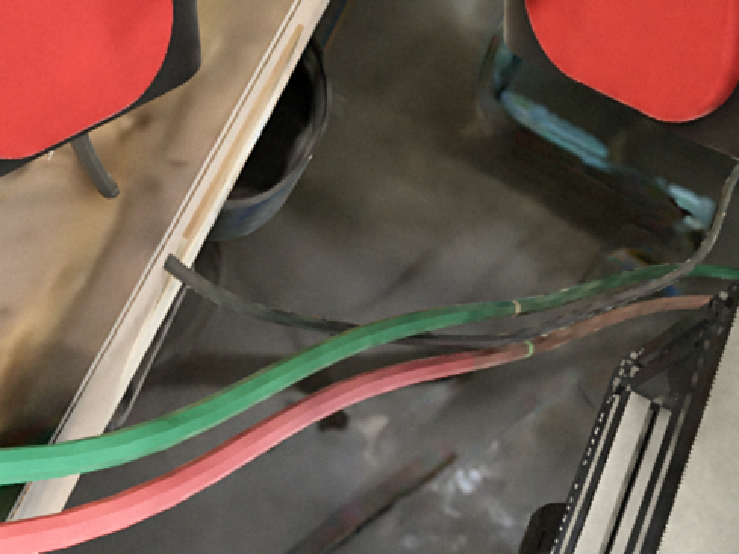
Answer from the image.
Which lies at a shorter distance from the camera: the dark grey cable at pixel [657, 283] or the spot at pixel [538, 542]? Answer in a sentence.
The dark grey cable at pixel [657, 283] is nearer the lens.
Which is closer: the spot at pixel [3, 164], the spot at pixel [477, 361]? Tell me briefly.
Should be the spot at pixel [3, 164].
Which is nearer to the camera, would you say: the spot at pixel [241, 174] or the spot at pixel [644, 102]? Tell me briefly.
The spot at pixel [644, 102].
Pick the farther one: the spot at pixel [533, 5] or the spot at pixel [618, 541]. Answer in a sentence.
The spot at pixel [618, 541] lies farther out.
